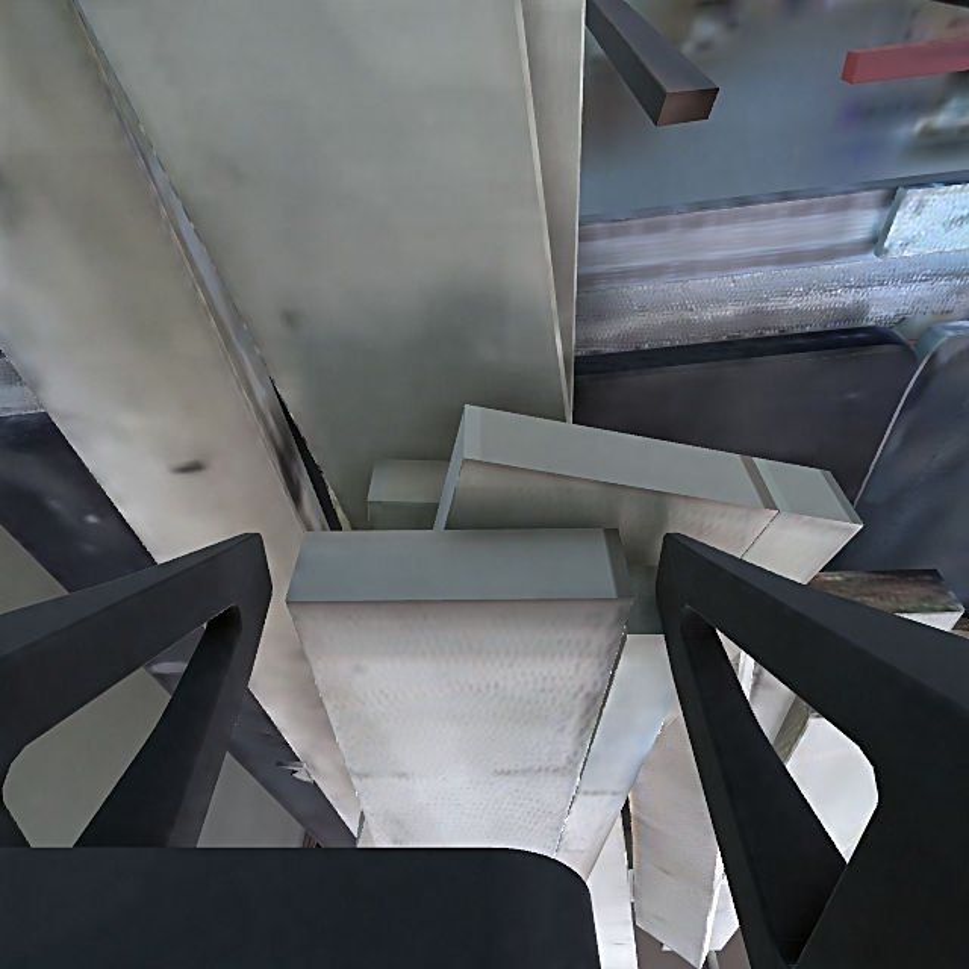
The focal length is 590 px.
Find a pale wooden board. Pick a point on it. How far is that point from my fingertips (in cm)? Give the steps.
Where the fingertips would meet: pixel (463, 560), depth: about 11.5 cm
Pale wooden board: pixel (507, 707), depth: about 13.2 cm
Forward = object depth - fingertip depth = 13.2 - 11.5 = 1.7 cm
Right of the fingertips: about 0.9 cm
Down from the fingertips: about 3.5 cm
Distance = sqrt(forward^2 + right^2 + down^2) = sqrt(1.7^2 + 0.9^2 + 3.5^2) = 4.0 cm
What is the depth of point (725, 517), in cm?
11.4
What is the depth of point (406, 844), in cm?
19.8
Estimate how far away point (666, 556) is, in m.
0.110
